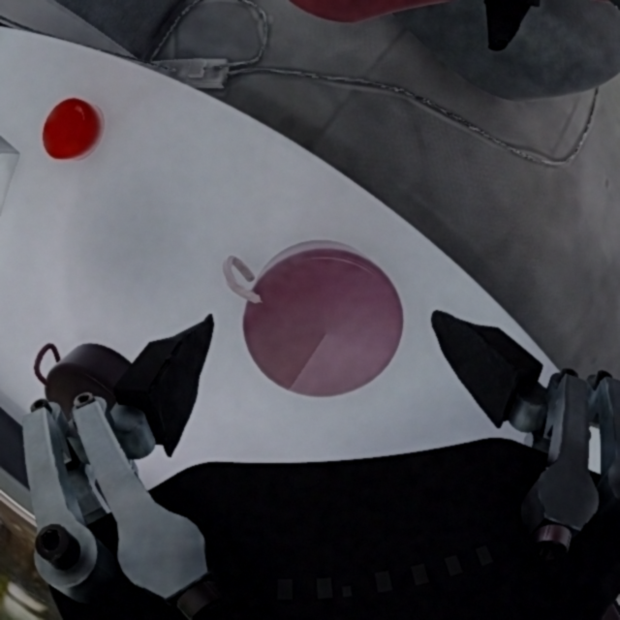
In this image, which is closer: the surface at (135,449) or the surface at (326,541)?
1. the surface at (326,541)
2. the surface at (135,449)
1. the surface at (326,541)

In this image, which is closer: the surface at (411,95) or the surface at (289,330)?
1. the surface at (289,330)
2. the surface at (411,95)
1. the surface at (289,330)

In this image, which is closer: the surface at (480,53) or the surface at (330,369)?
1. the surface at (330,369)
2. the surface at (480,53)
1. the surface at (330,369)

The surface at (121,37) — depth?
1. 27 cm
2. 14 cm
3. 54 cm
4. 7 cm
1. 27 cm

